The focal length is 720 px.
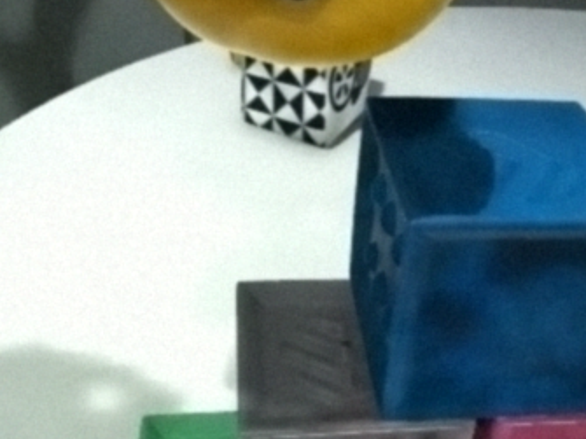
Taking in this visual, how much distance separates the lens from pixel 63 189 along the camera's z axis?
0.441 m

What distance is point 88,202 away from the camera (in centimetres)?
43.0

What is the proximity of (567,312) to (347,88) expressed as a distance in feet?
1.201

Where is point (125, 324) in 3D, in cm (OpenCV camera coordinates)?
(-7.9, 5.1, 34.1)

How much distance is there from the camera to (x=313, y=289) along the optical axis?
197 millimetres

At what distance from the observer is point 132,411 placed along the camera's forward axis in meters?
0.296

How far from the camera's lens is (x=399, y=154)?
14.8 centimetres

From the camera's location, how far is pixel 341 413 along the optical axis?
162mm

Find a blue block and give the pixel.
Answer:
[564,254]

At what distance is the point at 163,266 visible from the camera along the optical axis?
0.379 metres

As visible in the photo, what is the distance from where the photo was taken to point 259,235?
407 mm

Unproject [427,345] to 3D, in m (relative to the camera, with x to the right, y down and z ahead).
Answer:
(0.029, 0.027, 0.148)
